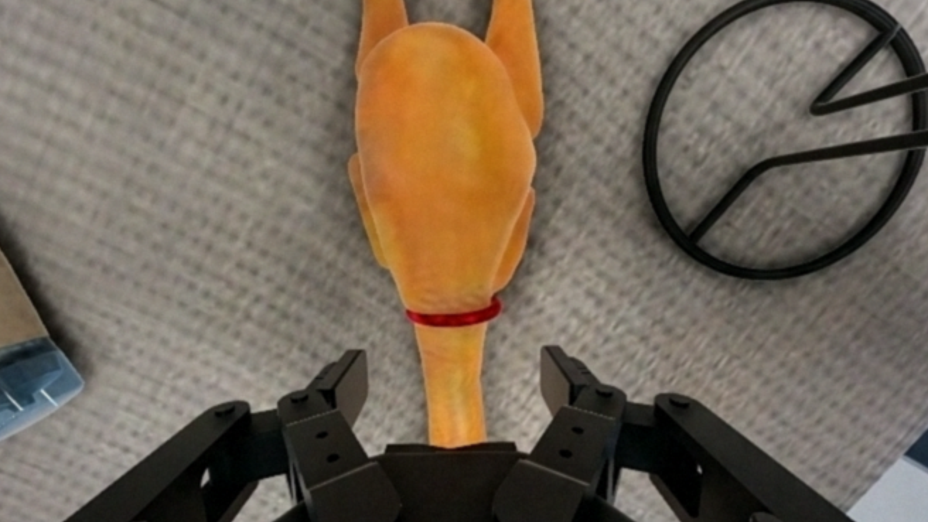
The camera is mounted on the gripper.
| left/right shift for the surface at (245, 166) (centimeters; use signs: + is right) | -10.0 |
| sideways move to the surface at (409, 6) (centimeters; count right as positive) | -2.0 |
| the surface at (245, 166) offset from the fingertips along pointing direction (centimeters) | 3.2 |
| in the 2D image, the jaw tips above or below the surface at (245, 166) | below |
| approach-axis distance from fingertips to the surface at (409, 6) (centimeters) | 3.1 |
